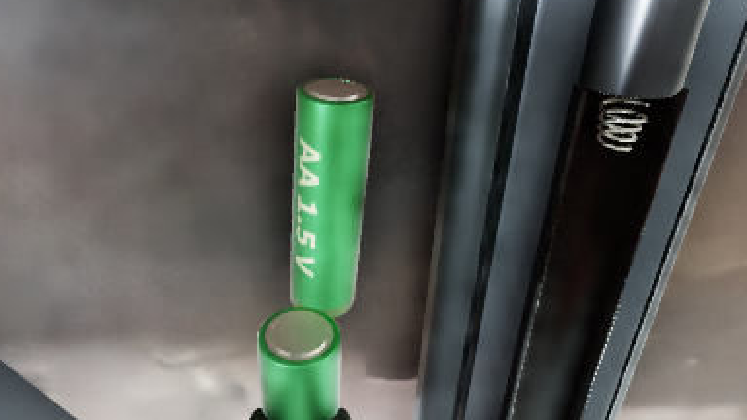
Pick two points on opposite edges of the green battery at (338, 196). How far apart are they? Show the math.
Actual size ≈ 1.3 cm
Opposite edges: (294, 195), (363, 198)
Size in pixels = √((363 - 294)² + (198 - 195)²) = 69 px
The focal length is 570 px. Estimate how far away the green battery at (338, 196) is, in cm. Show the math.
Distance from the camera = focal length × actual size / size in pixels = 570 × 1.3 / 69 = 10.7 cm
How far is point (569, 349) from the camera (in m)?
0.12
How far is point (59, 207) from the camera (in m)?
0.12
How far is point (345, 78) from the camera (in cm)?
10.8
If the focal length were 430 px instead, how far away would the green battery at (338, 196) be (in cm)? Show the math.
Distance from the camera = focal length × actual size / size in pixels = 430 × 1.3 / 69 = 8.1 cm
